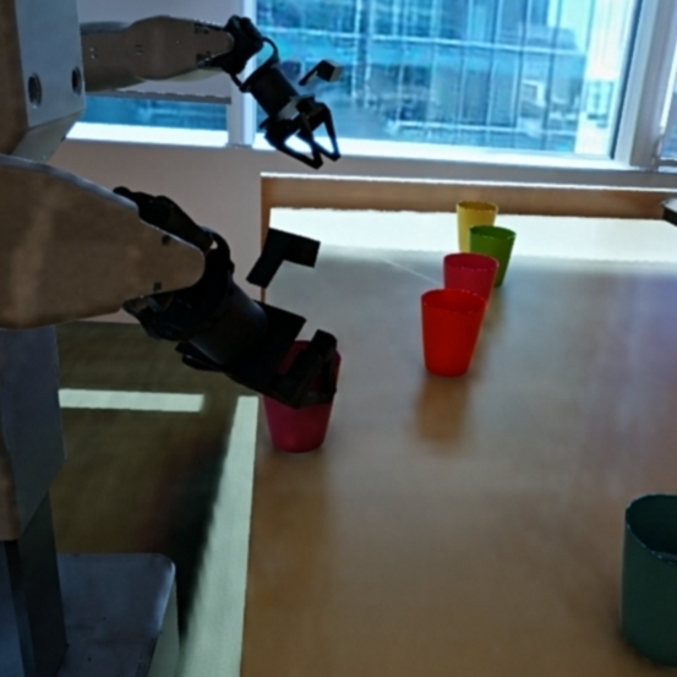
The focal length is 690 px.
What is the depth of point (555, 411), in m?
0.75
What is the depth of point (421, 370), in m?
0.82
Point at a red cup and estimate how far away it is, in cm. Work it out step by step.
Pixel: (445, 340)
Endpoints: (453, 289), (453, 377)
Size in pixels = 377 − 289 = 88 px
True size ≈ 10.7 cm
Depth = focal length × true size / size in pixels = 690 × 10.7 / 88 = 83.9 cm
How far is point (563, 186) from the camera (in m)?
1.63
